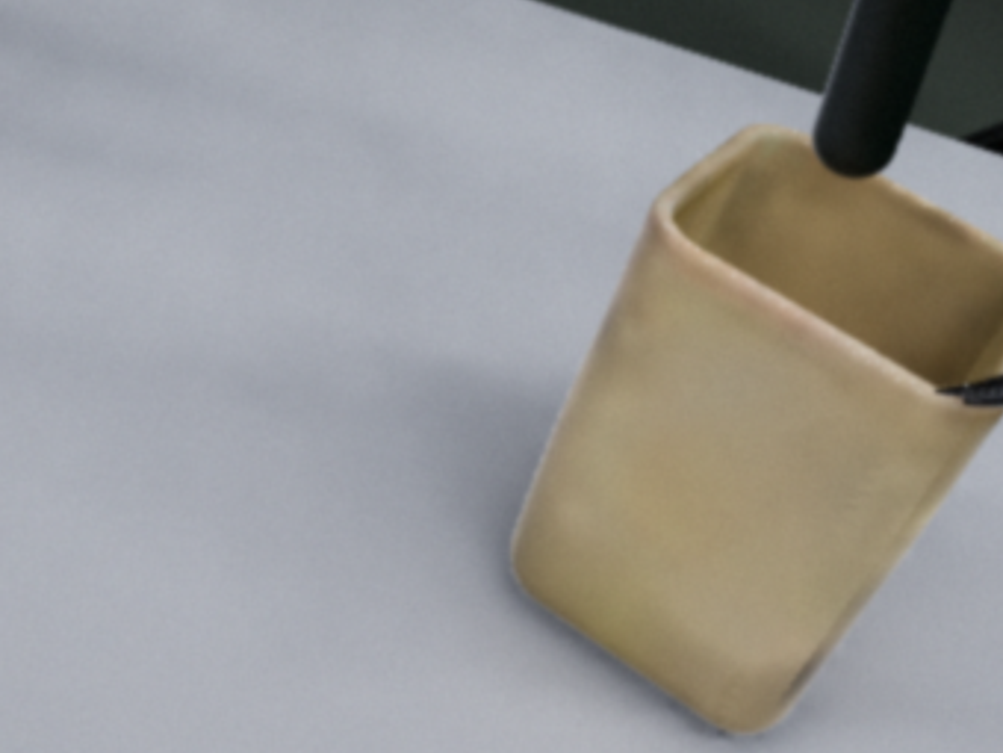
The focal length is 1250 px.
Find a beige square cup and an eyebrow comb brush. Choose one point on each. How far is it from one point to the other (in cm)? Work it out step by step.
Beige square cup: at (792, 311), depth ~ 23.6 cm
Eyebrow comb brush: at (986, 391), depth ~ 21.9 cm
Offset across the image ~ 3.5 cm
Depth offset = 23.6 - 21.9 = 1.7 cm
Total distance = sqrt(offset across the image**2 + depth offset**2) = sqrt(3.5**2 + 1.7**2) = 3.9 cm
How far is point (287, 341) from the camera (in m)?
0.341
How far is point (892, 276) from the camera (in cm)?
30.7
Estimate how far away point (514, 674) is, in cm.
27.9
